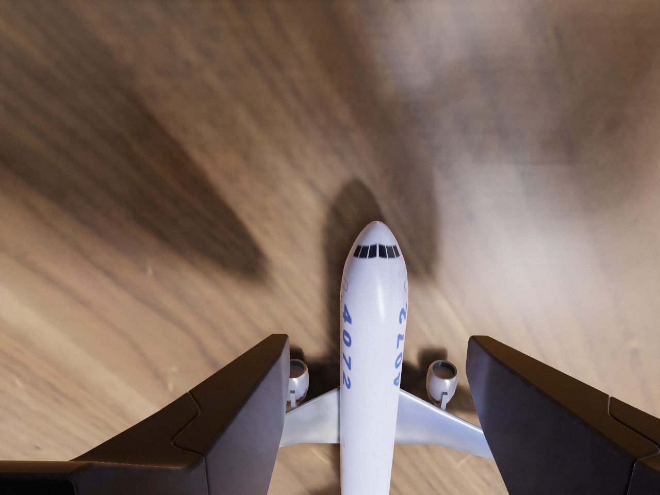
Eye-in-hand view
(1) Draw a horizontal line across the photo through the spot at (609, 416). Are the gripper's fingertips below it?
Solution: no
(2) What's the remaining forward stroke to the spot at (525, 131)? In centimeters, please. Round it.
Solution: 1 centimeter
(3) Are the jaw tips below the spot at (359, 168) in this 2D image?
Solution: yes
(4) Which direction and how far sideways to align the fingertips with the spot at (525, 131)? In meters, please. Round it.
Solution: right 0.03 meters
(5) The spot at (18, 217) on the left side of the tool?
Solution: yes
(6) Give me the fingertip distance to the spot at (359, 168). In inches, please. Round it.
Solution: 2 inches
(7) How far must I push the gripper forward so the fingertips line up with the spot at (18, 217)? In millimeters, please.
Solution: 16 millimeters
